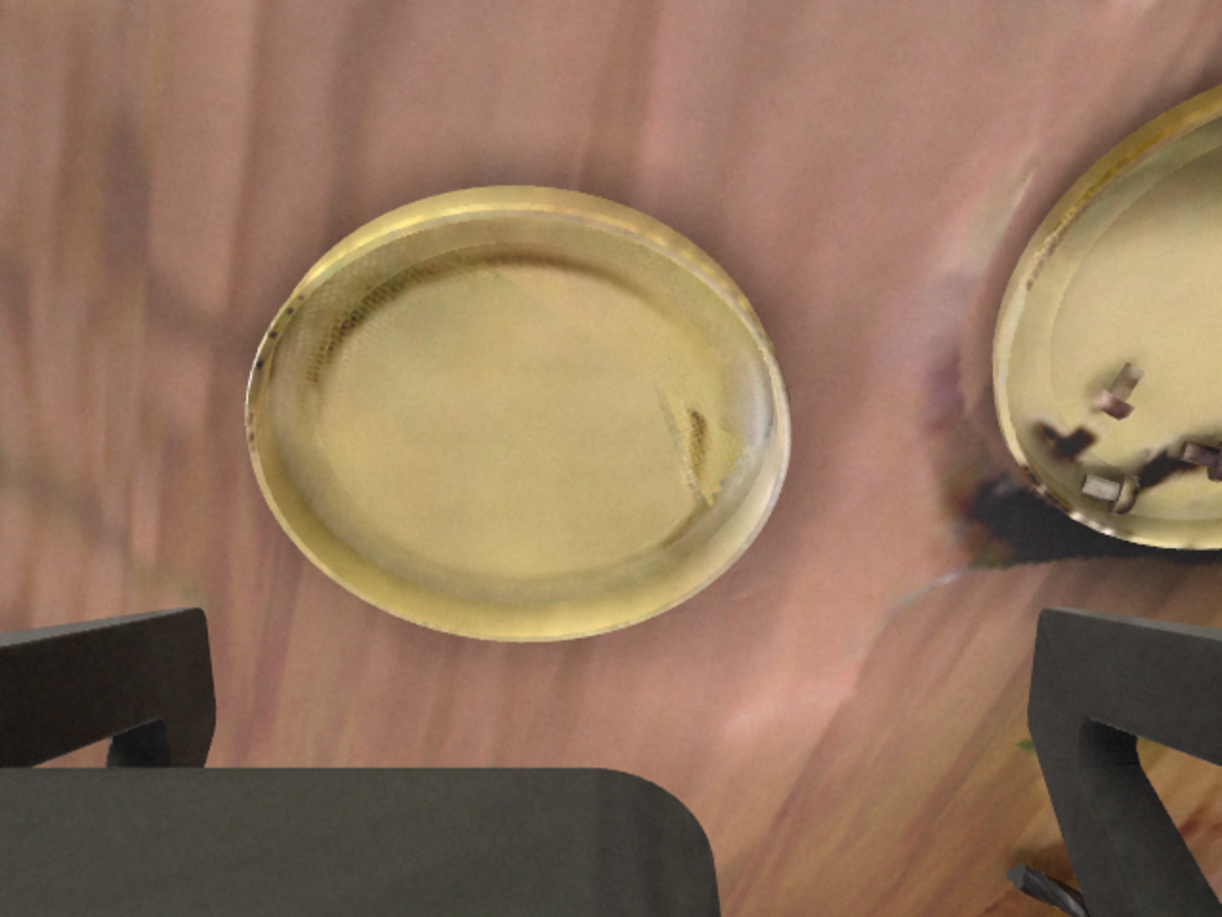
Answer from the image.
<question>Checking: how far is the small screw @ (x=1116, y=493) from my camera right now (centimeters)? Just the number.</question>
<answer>17.6</answer>
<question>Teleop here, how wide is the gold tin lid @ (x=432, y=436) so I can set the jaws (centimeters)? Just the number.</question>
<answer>7.1</answer>
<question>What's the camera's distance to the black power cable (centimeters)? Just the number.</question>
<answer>23.6</answer>
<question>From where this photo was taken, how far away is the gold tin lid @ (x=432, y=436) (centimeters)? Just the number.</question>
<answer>17.2</answer>
